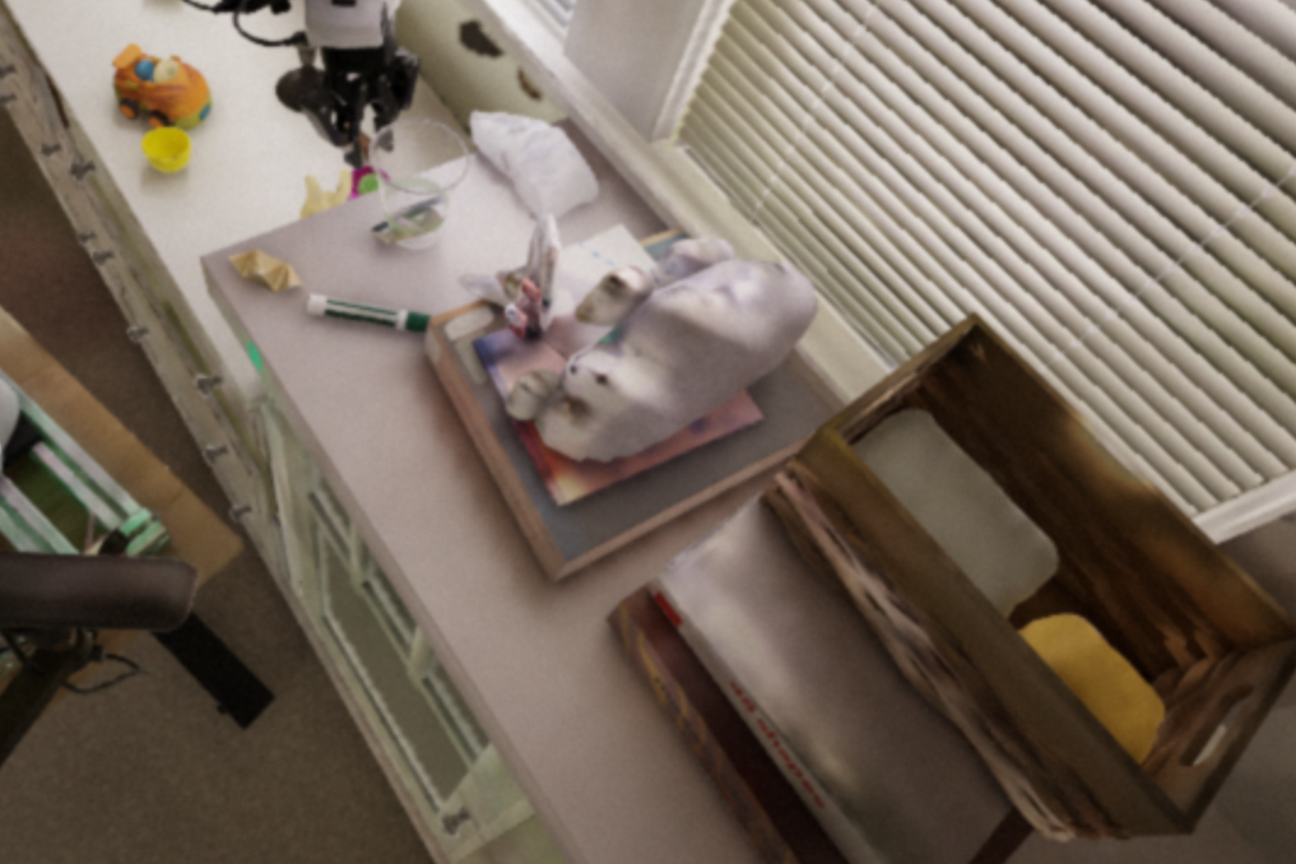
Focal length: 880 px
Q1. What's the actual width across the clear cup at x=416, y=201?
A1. The clear cup at x=416, y=201: about 8.6cm.

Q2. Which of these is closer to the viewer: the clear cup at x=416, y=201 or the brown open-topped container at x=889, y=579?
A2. The brown open-topped container, by the look of it.

